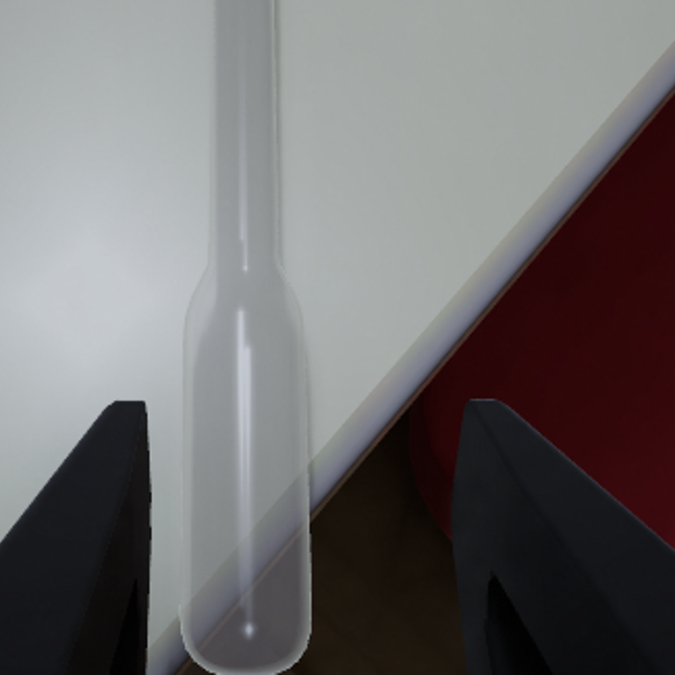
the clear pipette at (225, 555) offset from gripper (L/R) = left 7 mm
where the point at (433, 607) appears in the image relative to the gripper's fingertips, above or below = below
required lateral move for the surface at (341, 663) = right
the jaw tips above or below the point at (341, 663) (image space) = above
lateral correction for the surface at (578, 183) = right 38 mm
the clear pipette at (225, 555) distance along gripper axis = 6 mm
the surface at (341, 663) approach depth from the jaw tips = 249 mm
